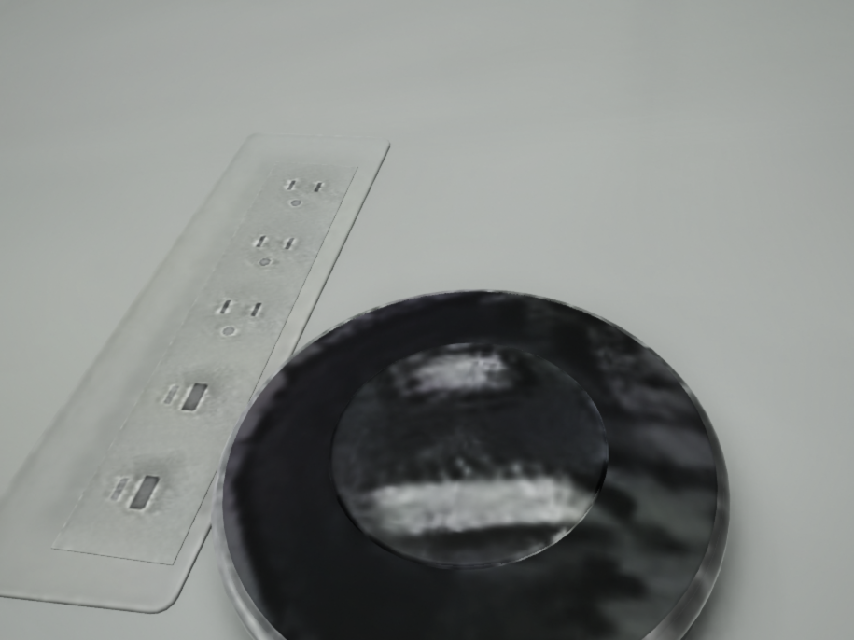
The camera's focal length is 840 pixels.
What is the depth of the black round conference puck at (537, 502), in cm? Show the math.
Actual size ≈ 13.2 cm
Opposite edges: (212, 502), (729, 502)
Size in the image = 729 − 212 = 517 px
Depth = focal length × actual size ÷ size in the image = 840 × 13.2 ÷ 517 = 21.4 cm
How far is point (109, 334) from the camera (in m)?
0.305
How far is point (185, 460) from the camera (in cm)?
26.2
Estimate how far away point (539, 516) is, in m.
0.203
